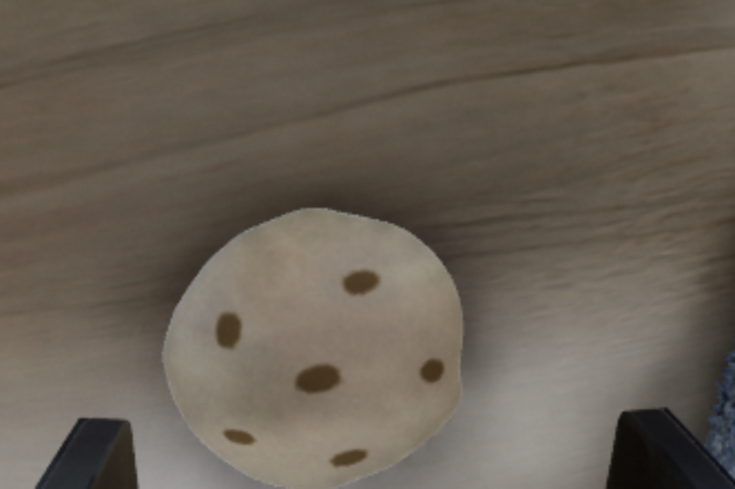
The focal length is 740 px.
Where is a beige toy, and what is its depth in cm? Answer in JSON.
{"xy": [291, 403], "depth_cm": 11.7}
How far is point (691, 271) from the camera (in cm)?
15.3
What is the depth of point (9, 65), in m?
0.147
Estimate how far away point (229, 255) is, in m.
0.125
